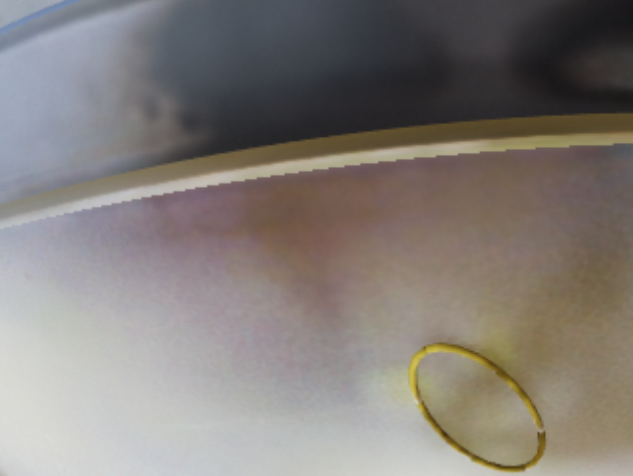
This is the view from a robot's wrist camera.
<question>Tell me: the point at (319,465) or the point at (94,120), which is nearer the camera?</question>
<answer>the point at (94,120)</answer>
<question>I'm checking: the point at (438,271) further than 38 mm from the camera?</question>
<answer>yes</answer>
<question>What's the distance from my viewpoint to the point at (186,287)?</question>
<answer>105 mm</answer>
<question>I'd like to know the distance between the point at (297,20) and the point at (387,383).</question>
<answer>75 mm</answer>
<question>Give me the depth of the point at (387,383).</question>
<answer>109 mm</answer>
